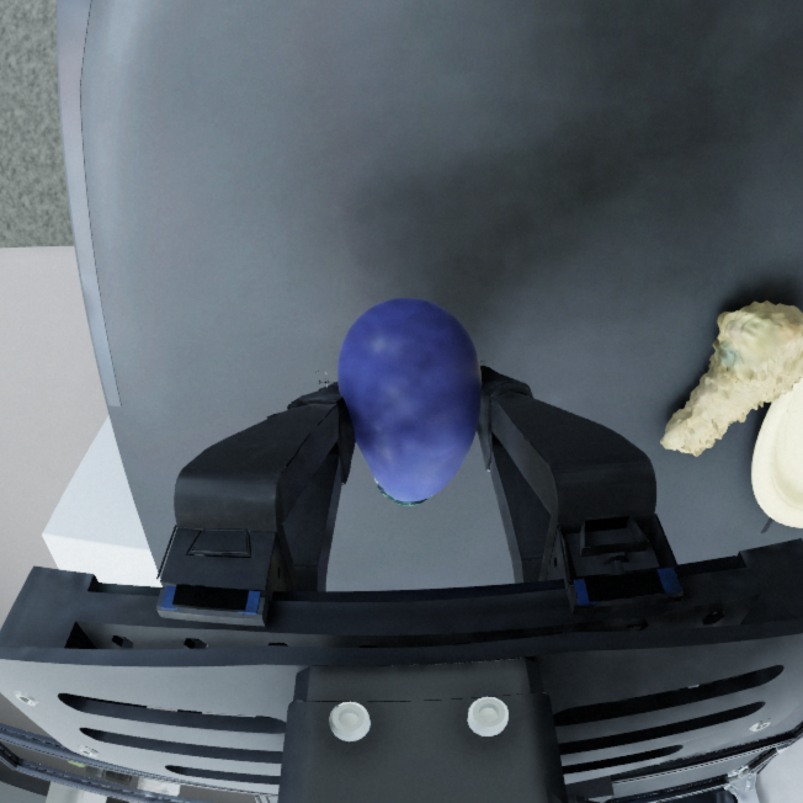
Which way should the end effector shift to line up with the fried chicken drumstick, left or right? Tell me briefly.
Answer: The answer is right.
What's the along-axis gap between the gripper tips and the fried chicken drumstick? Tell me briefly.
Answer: 0.023 m more.
